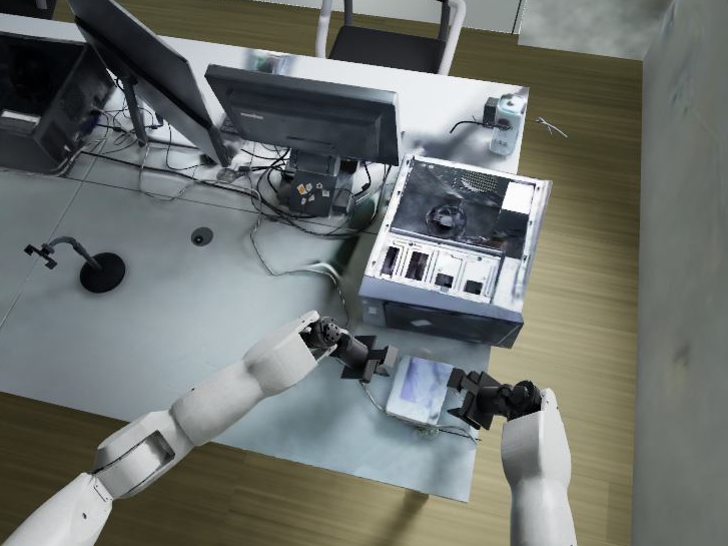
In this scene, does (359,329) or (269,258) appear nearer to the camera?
(359,329)

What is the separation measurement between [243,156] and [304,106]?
0.428 m

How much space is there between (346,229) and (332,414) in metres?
0.485

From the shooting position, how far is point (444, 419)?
1289 millimetres

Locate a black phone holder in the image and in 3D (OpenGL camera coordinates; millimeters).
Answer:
(105, 276), at (-649, -7, -1465)

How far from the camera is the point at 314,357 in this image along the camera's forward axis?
120.5 centimetres

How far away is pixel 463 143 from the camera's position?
164.0cm

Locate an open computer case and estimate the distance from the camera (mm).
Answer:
(484,222), 1492 mm

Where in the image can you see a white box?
(412, 386)

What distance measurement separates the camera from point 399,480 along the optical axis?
4.050 feet

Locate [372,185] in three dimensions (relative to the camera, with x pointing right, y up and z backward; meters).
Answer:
(0.022, 0.239, -1.588)

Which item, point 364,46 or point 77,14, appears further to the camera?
point 364,46

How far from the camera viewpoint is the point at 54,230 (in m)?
1.569

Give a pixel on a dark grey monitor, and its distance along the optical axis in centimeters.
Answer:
[362,125], 128.0 centimeters

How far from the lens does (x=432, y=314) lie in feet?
4.105

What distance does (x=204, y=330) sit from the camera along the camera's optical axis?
141.5 cm

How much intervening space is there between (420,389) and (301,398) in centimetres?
27.1

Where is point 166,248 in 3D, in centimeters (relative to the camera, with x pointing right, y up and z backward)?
(-51.7, 6.3, -152.7)

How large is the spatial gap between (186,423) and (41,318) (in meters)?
0.625

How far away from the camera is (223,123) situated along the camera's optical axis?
1.683 meters

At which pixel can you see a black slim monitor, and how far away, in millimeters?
[101, 27], 1524 millimeters

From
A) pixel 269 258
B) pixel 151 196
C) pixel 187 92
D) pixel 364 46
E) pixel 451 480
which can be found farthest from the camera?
pixel 364 46
